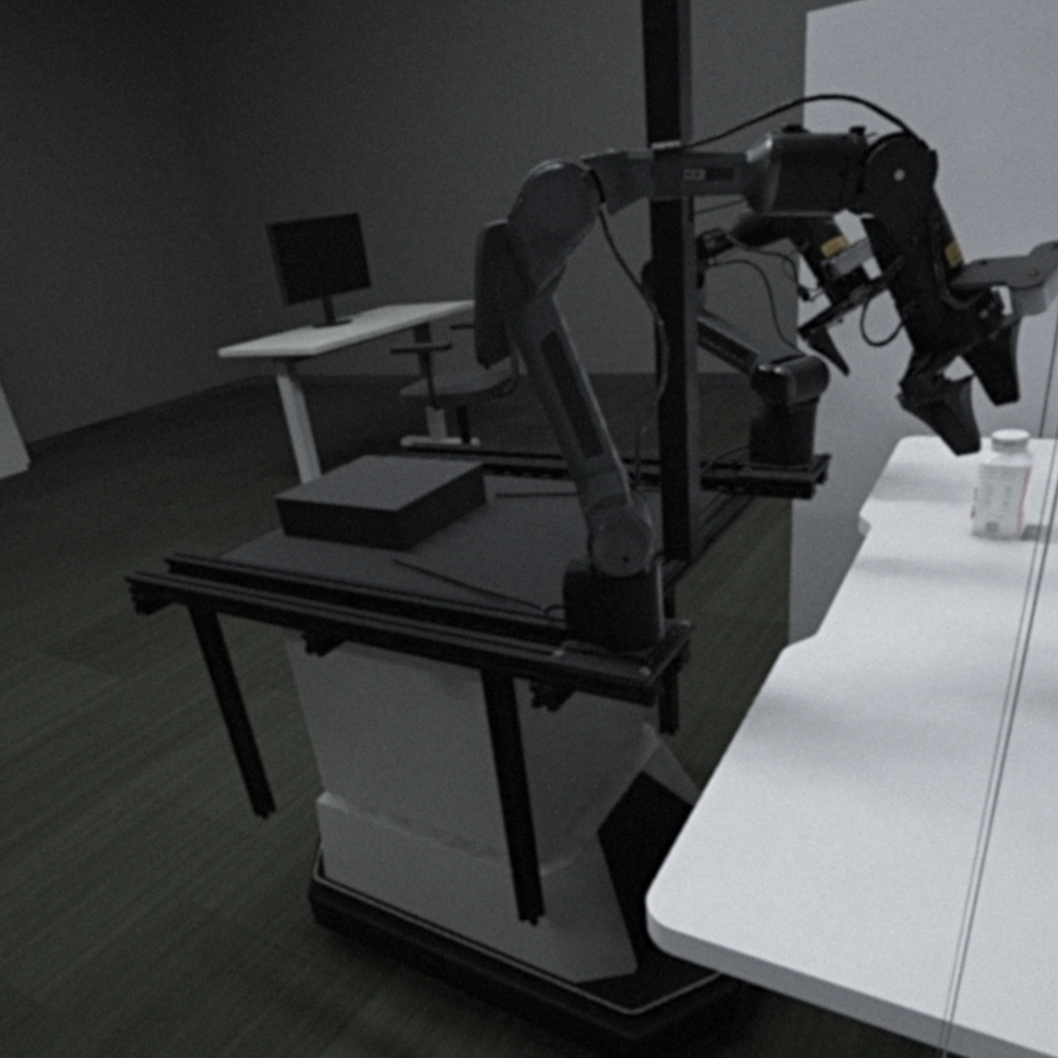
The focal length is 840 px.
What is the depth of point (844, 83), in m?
1.330
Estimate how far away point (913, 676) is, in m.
0.798
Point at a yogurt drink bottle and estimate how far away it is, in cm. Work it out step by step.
Location: (996, 510)
Opposite edges: (995, 537), (1009, 447)
Apparent size = sqrt((1009 - 995)**2 + (537 - 447)**2) = 91 px
True size ~ 11.0 cm
Depth = focal length * true size / apparent size = 840 * 11.0 / 91 = 101.5 cm
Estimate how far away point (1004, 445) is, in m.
1.005
